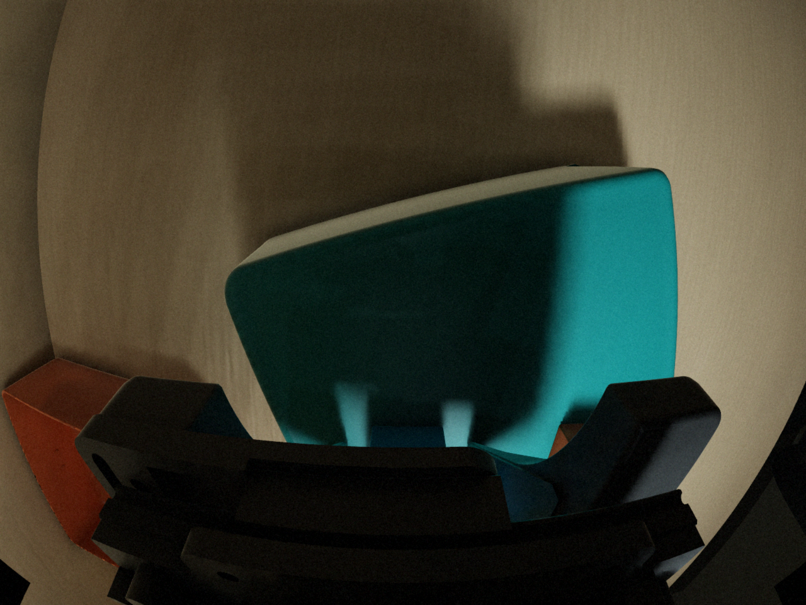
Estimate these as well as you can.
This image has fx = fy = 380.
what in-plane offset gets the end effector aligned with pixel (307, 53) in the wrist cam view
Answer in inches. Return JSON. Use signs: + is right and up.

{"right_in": -2, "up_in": 7}

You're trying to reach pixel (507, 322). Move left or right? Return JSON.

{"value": "right"}

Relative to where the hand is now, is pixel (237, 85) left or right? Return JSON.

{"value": "left"}

